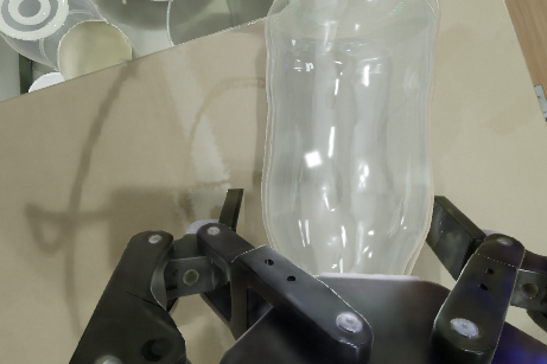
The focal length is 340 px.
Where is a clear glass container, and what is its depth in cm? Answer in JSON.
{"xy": [345, 78], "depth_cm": 12.0}
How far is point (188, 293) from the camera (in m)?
0.115
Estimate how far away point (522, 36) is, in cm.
112.6
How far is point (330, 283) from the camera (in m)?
0.096
